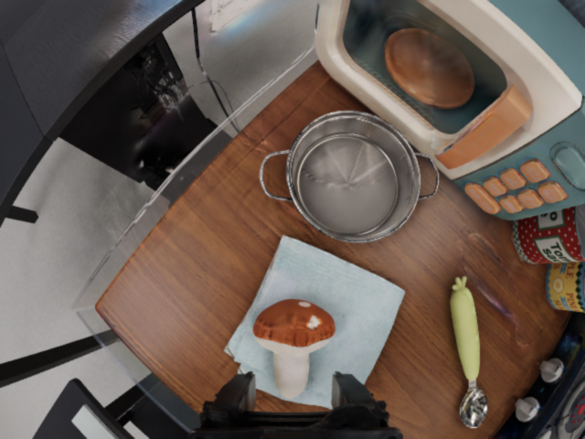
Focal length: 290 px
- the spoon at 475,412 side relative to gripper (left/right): right
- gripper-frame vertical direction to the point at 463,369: down
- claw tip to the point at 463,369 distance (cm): 15.5
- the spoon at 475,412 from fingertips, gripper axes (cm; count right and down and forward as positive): [17.4, 6.8, 3.4]
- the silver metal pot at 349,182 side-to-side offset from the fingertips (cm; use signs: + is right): 4.6
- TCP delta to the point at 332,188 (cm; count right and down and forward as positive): [3.1, -14.4, 4.4]
